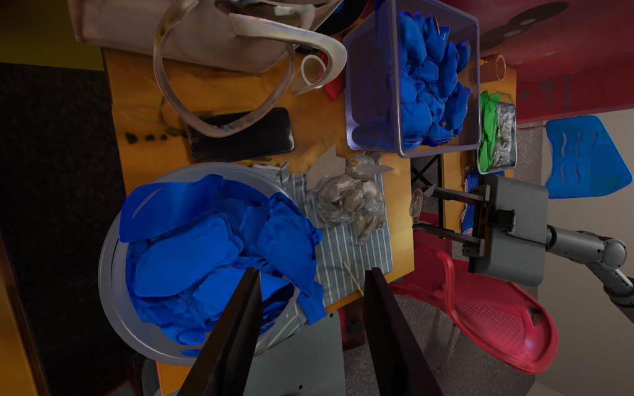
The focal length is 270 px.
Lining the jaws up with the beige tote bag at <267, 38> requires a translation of 4 cm left and 14 cm up.
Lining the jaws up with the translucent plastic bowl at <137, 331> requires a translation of 18 cm left and 13 cm down.
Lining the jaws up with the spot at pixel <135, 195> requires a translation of 17 cm left and 1 cm up.
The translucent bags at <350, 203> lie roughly 37 cm from the fingertips.
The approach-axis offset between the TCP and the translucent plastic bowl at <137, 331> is 11 cm.
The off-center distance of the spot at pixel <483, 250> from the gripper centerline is 24 cm right.
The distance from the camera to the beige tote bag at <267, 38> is 20 cm.
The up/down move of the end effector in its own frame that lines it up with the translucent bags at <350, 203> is 7 cm down.
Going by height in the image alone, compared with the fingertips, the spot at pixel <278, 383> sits lower.
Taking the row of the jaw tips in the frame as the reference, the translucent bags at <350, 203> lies above it.
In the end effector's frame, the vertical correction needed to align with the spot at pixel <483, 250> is 10 cm down.
